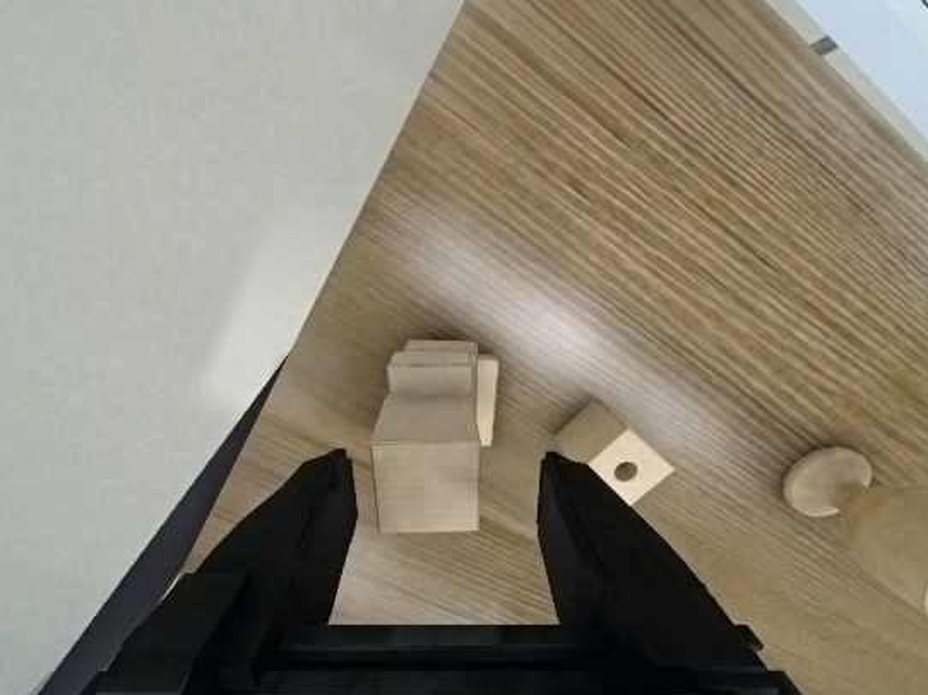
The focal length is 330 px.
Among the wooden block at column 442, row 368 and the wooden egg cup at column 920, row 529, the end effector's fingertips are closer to the wooden block.
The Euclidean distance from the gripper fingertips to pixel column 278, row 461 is 5 inches.
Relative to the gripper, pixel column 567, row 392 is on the right.
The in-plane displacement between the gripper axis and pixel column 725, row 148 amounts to 4 inches to the right and 4 inches up.
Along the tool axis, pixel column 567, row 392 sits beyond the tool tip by 3 inches.
